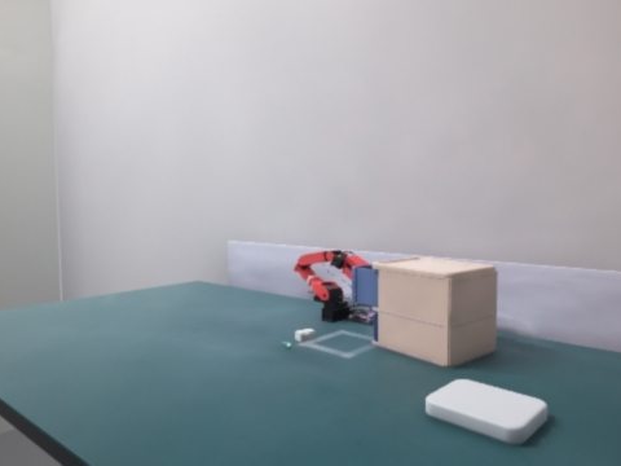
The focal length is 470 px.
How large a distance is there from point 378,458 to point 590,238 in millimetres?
586

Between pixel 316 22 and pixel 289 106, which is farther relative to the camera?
pixel 289 106

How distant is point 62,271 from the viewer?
232.9 cm

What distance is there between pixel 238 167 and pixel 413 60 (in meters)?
0.631

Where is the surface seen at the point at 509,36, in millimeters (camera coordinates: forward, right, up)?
(885, 383, 378)

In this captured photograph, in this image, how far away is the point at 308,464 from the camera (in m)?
0.467

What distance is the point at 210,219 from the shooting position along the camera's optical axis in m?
1.547

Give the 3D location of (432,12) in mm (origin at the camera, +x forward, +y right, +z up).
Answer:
(991, 261, 469)

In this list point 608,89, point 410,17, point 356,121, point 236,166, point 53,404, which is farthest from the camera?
point 236,166

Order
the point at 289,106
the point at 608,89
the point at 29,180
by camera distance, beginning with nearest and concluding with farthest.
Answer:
the point at 608,89, the point at 289,106, the point at 29,180

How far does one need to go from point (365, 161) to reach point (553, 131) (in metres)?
0.426

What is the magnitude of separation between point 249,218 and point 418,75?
0.651 meters

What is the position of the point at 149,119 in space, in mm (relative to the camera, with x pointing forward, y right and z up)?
(1757, -576, 407)

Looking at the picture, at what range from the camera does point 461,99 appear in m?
0.957

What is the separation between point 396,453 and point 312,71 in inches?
38.88

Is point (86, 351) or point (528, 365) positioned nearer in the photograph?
point (528, 365)

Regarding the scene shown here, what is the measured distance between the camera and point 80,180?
2.152m

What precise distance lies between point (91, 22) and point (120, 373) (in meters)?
1.774

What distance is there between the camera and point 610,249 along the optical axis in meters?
0.787

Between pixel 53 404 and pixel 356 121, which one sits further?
pixel 356 121

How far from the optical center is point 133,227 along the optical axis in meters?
1.869

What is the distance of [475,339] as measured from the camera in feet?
2.481

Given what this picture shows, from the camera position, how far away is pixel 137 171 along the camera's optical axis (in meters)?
1.830
